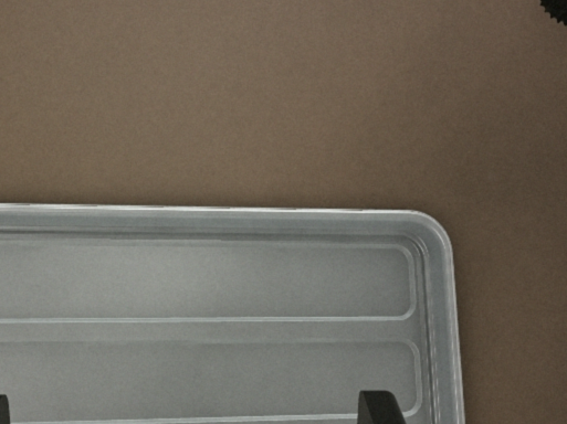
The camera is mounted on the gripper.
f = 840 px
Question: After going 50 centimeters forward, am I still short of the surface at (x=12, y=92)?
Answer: nope

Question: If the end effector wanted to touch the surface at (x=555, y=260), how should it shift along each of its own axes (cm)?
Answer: right 16.4 centimeters; down 4.3 centimeters; forward 21.9 centimeters

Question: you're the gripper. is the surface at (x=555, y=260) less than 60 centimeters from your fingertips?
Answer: yep

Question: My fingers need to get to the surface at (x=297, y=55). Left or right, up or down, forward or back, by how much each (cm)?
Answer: right 4.3 centimeters; up 4.9 centimeters; forward 24.5 centimeters

